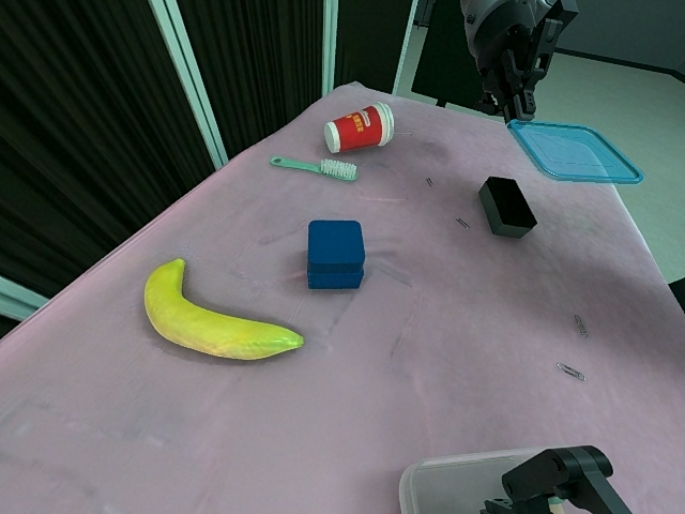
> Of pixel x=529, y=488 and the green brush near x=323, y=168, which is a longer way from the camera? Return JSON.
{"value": "green brush near x=323, y=168"}
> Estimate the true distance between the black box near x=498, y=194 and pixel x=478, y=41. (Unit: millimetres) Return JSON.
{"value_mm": 236}
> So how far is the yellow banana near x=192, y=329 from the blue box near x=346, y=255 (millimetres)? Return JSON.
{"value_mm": 163}
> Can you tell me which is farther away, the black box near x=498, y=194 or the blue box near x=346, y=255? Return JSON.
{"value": "black box"}
